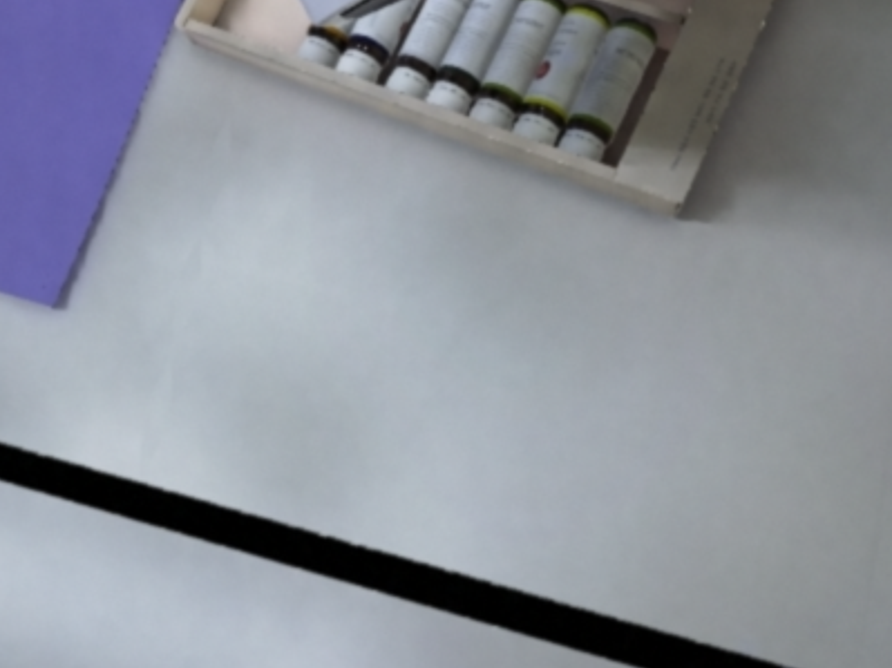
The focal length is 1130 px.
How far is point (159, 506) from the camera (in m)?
0.69
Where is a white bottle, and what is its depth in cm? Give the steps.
Pixel: (636, 39)
Endpoints: (589, 131), (640, 20)
Apparent size = sqrt((640 - 589)**2 + (131 - 20)**2) = 122 px
Real size ~ 6.3 cm
Distance from the camera = focal length * real size / apparent size = 1130 * 6.3 / 122 = 58.4 cm
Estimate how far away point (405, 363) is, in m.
0.56
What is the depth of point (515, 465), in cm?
54.2
